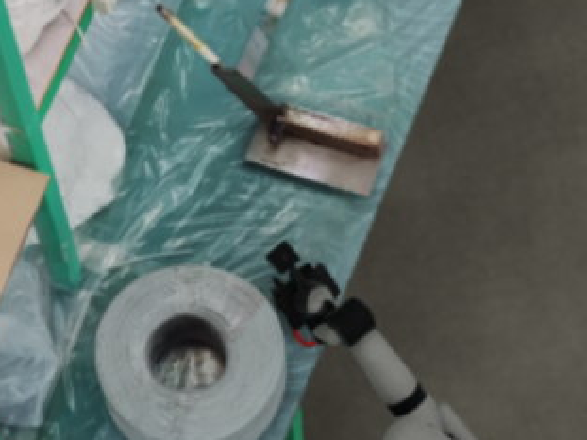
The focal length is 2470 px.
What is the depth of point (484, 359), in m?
4.893
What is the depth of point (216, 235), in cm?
424.2
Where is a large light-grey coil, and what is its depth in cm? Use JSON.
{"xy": [142, 412], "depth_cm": 399.8}
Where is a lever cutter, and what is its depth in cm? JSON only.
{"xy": [336, 159], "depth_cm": 426.3}
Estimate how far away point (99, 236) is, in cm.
426.1
